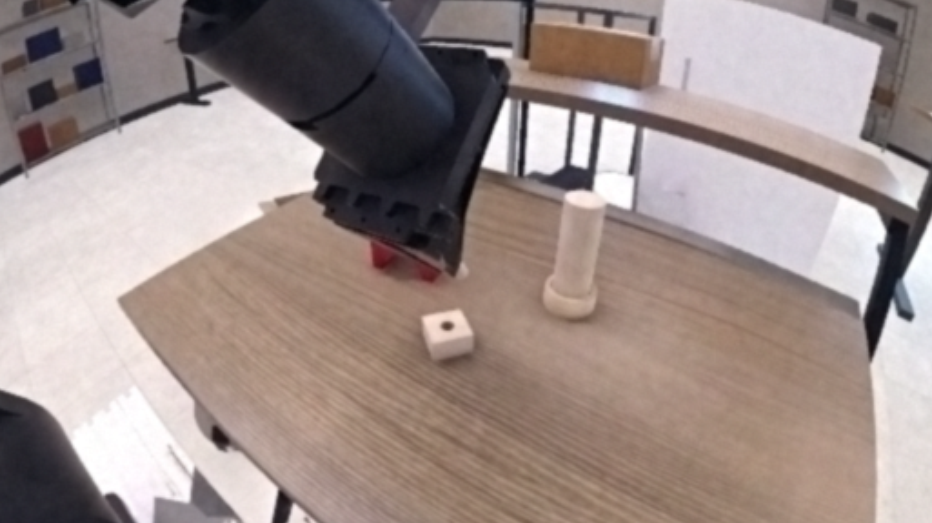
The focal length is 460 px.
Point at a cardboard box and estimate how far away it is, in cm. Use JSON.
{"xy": [622, 59], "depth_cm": 45.8}
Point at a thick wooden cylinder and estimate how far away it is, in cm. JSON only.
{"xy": [580, 207], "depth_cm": 29.8}
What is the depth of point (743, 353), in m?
0.32
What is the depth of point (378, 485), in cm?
23.5
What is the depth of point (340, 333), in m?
0.33
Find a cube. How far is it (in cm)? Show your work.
Pixel: (440, 342)
Endpoints: (425, 339), (470, 329)
Size in the image = √((470 - 425)² + (339 - 329)²) = 46 px
Physical size ≈ 3.1 cm
Distance from the camera = focal length · physical size / size in the image = 460 · 3.1 / 46 = 31.0 cm
